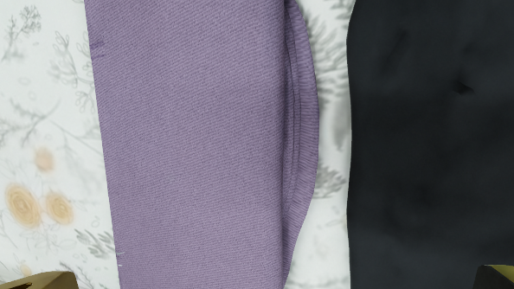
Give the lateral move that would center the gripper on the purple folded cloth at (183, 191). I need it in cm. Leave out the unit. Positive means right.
-5.3
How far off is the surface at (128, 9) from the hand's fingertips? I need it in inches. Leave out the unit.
6.7
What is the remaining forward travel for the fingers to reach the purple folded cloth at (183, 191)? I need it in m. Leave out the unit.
0.120
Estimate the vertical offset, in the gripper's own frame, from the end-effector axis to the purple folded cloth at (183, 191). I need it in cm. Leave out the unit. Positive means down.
5.5
